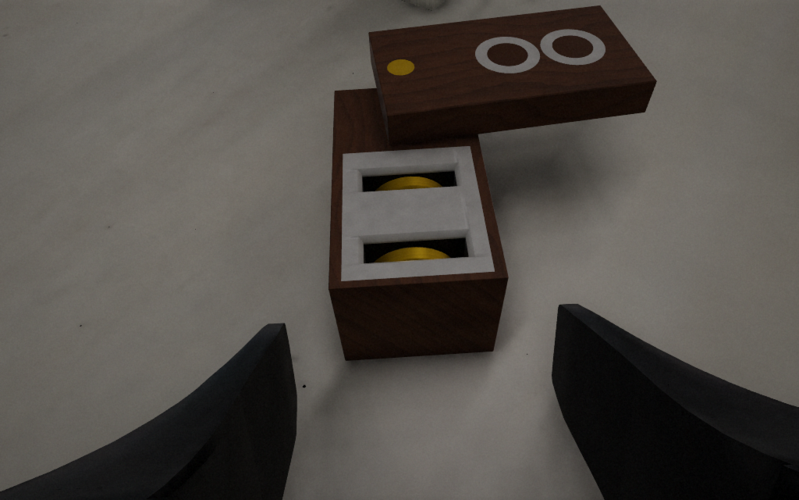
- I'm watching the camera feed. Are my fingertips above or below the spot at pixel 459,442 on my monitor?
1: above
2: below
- 1
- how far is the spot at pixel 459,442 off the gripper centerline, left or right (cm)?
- Right: 1.0cm
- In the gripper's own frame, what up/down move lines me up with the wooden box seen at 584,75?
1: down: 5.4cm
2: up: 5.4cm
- 2
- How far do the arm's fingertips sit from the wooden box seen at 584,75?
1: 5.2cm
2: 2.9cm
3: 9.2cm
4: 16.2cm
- 3
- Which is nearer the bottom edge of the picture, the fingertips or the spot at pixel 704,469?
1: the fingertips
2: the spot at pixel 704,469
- 2
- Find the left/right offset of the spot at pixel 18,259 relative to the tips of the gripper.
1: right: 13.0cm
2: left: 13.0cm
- 2
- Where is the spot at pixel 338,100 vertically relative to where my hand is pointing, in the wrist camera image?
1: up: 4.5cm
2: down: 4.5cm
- 1
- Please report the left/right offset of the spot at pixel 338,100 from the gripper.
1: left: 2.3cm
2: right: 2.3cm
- 1
